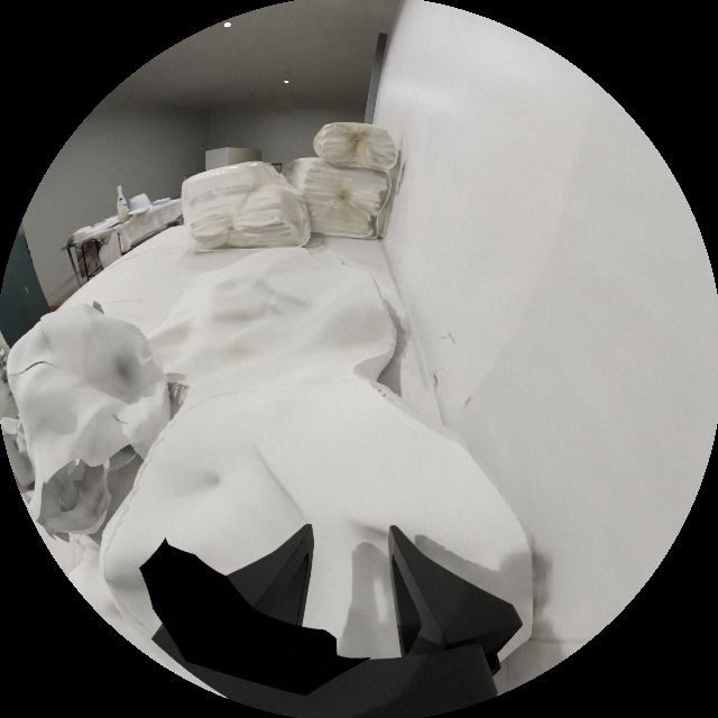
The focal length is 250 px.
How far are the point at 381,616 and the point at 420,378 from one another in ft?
1.272

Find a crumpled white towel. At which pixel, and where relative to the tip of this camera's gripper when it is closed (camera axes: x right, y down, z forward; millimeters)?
(88, 397), offset (-225, -51, 21)

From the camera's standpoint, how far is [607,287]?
112 millimetres

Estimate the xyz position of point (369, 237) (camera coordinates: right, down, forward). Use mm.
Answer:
(49, -556, 1056)

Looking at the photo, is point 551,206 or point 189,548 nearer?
point 189,548

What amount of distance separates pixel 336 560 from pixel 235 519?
0.219ft

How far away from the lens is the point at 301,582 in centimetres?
7.3

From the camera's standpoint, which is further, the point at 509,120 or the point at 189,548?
the point at 509,120

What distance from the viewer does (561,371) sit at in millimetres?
162

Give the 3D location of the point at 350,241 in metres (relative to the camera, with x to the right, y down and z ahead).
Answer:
(-0.036, -0.498, 0.987)

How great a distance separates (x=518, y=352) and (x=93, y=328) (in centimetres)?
43.4

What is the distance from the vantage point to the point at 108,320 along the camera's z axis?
0.173m

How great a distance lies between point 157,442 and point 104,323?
15.7cm

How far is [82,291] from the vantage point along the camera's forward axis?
0.558 meters

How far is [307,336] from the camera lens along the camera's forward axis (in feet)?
1.349

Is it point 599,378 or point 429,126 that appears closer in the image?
point 599,378

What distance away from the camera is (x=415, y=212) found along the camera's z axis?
611 millimetres

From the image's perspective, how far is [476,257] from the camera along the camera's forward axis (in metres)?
0.310
